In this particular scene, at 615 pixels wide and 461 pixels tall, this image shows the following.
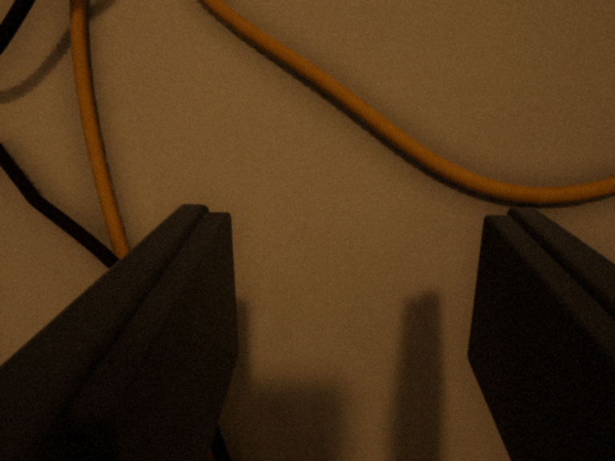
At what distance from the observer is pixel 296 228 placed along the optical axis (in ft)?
0.382

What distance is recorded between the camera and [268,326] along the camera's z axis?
117 mm

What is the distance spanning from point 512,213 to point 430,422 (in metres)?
0.062

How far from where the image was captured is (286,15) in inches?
4.66

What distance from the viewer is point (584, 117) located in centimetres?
10.8

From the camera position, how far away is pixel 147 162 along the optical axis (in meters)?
0.122

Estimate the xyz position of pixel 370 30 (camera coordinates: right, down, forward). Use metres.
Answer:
(0.014, -0.045, 0.116)

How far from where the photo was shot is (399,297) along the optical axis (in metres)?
0.113

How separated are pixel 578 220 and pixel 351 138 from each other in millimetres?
50

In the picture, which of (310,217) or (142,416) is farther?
(310,217)

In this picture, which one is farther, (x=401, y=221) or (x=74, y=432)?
(x=401, y=221)

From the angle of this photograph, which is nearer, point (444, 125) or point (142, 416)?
point (142, 416)

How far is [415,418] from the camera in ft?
0.365

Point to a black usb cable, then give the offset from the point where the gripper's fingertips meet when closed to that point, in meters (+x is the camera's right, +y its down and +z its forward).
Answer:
[23, 180], offset (-0.072, -0.020, 0.047)

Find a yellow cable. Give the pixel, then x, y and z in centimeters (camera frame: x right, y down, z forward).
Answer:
(102, 174), at (-4.7, -1.3, 12.0)

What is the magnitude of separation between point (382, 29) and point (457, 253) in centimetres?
5.2

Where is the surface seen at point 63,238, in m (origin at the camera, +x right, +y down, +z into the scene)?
(-0.058, 0.002, 0.125)

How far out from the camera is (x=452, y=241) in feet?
0.366
